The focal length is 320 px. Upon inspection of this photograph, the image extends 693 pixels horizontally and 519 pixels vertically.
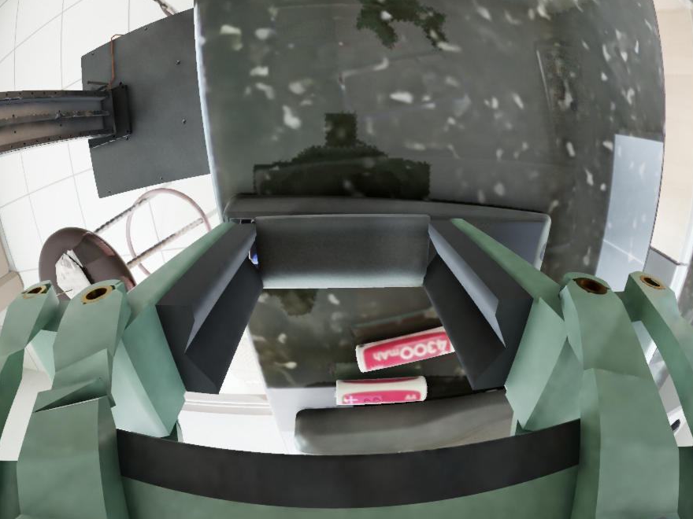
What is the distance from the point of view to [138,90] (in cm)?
72.1

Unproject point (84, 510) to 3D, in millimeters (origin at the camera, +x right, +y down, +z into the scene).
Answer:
(-18, 17, 11)

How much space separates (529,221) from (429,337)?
7.4 centimetres

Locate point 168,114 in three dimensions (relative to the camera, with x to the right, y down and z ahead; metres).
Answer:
(-0.520, -0.435, 0.762)

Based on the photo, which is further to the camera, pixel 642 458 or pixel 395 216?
pixel 395 216

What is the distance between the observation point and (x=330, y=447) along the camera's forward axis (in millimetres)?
157

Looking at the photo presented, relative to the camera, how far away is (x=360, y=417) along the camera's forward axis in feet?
0.566

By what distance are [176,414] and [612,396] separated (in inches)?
2.66

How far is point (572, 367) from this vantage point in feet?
0.132

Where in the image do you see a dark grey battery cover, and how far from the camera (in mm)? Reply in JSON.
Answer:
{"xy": [278, 244], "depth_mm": 94}

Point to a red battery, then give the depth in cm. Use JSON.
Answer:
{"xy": [422, 343], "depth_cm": 14.7}

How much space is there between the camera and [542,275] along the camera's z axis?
0.182ft

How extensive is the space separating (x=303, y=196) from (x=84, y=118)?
3.120 feet

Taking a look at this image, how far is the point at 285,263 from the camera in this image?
0.096 metres

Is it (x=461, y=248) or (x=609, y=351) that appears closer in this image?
(x=609, y=351)

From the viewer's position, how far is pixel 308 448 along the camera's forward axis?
0.157m

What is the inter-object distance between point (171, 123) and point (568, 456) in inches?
39.96

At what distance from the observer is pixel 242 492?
1.9 cm

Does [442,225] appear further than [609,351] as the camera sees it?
Yes

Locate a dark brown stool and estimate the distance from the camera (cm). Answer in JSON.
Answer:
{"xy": [94, 257], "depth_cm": 57.0}
